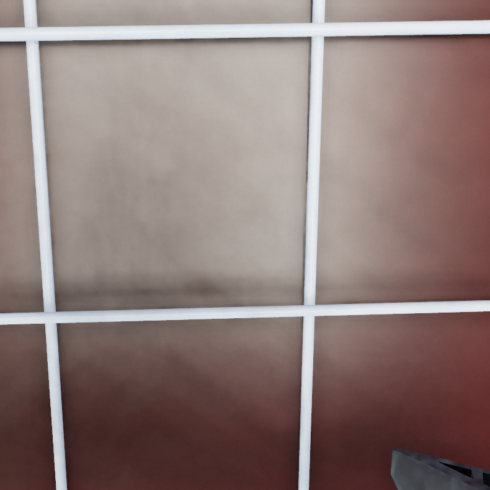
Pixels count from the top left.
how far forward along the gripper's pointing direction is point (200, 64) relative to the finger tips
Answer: Close to 29 mm.
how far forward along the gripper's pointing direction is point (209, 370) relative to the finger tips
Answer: Close to 29 mm.
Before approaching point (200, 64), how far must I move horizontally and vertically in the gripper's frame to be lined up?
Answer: Go 4 mm right and 64 mm up.
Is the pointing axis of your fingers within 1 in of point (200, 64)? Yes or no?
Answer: No
